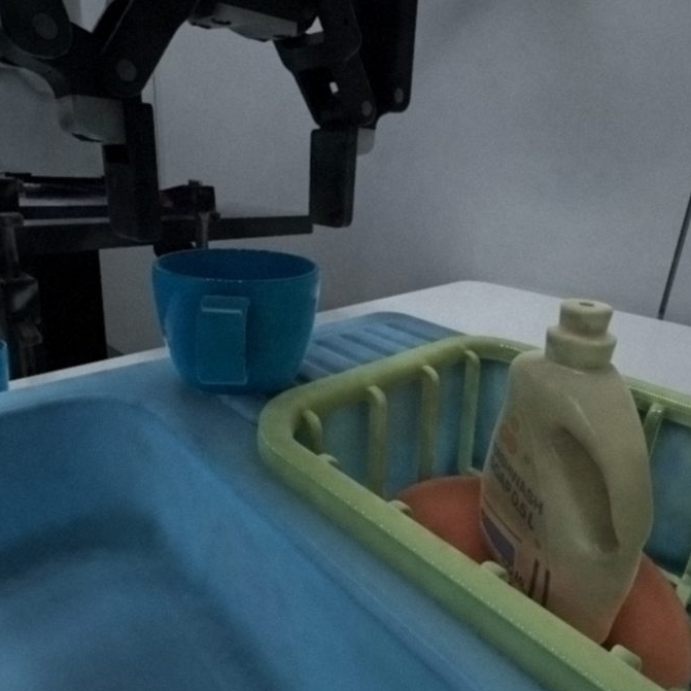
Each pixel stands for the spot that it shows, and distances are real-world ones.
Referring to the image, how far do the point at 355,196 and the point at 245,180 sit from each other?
0.403 metres

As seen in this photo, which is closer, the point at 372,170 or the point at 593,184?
the point at 593,184

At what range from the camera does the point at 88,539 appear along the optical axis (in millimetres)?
180

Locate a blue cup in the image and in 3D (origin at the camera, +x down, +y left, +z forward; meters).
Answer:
[267,325], at (-0.006, 0.025, 0.155)

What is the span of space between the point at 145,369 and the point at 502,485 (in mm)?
136

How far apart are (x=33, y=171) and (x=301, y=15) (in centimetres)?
50.1

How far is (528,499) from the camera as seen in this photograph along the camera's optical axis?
14.9 cm

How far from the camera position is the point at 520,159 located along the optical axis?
32.39 inches

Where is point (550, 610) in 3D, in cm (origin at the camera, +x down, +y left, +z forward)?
(7.8, -6.0, 14.7)

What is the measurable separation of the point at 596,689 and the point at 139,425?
0.144m

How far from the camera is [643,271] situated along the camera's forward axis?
0.739m

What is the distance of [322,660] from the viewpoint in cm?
11.3

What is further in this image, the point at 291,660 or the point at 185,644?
the point at 185,644

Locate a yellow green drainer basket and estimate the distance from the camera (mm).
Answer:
[404,548], 101 mm

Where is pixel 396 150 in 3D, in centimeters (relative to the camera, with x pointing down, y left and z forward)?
(-39.3, -10.4, 98.2)

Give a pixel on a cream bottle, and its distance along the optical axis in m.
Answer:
[556,552], 0.140 m

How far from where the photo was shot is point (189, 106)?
1.428 m

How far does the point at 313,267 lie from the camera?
180 millimetres

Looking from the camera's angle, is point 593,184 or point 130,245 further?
point 593,184

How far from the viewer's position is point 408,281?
103.4 cm
